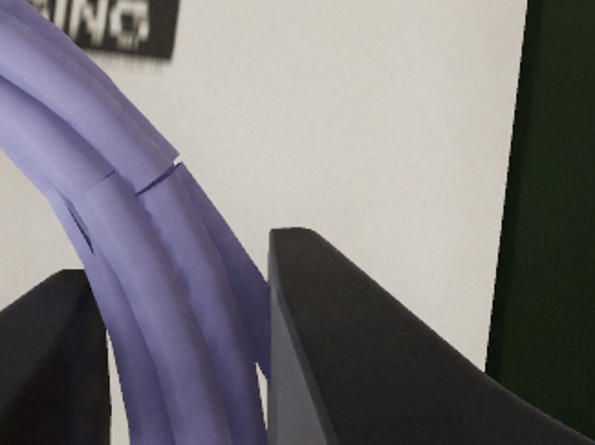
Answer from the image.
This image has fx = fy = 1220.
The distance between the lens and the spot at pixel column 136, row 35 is 11.9 cm.
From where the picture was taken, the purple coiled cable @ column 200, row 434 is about 6.6 cm away.
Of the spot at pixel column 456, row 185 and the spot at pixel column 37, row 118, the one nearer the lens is the spot at pixel column 37, row 118.
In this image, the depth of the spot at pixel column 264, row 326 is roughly 7.1 cm.
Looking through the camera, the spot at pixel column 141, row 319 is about 6.6 cm away.
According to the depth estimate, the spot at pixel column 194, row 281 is 6.7 cm from the camera.
